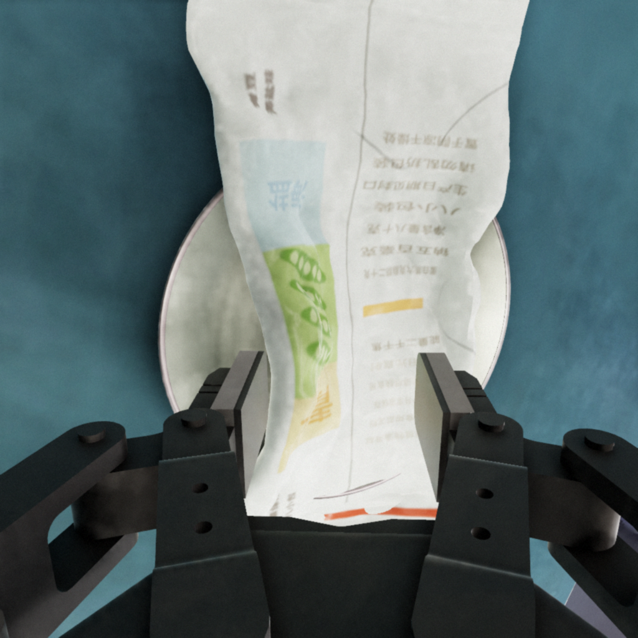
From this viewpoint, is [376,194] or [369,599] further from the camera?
[376,194]

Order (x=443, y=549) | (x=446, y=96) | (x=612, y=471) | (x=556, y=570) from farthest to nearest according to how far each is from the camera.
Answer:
(x=556, y=570)
(x=446, y=96)
(x=612, y=471)
(x=443, y=549)

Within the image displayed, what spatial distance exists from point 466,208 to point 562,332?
0.323 feet

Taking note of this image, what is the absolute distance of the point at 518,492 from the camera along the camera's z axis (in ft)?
0.27

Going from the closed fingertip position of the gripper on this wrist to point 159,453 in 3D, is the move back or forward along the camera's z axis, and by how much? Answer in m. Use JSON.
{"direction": "back", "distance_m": 0.042}

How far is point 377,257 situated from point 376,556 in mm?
137

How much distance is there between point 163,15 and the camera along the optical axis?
164 mm

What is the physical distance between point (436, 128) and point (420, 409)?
0.10 meters

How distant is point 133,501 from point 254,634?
5.9 centimetres

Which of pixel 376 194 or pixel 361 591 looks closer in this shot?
pixel 361 591

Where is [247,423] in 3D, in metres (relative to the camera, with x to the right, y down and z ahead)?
(-0.016, 0.023, 0.128)

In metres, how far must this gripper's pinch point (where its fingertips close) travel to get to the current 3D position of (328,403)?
0.04

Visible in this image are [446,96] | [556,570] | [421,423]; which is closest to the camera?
[421,423]

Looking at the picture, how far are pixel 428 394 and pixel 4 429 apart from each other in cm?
13.3

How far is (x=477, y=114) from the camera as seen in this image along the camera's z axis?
19.3cm

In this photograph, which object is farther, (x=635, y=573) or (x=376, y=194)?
(x=376, y=194)

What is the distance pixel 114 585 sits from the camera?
210 mm

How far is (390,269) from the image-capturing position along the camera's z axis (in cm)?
20.7

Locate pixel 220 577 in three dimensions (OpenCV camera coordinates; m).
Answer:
(-0.011, 0.029, 0.064)

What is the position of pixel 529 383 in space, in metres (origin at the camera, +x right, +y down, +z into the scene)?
(0.097, 0.030, 0.262)

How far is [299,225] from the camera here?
17.3 cm

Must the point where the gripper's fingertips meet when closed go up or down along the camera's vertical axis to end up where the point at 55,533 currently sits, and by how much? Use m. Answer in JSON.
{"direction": "down", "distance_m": 0.054}

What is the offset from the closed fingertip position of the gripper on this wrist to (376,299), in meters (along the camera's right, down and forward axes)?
(0.015, -0.027, 0.053)

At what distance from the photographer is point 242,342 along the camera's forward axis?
0.20 meters

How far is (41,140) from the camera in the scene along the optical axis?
0.16 m

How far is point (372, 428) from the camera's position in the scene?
218mm

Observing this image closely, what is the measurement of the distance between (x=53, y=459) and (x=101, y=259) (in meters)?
0.09
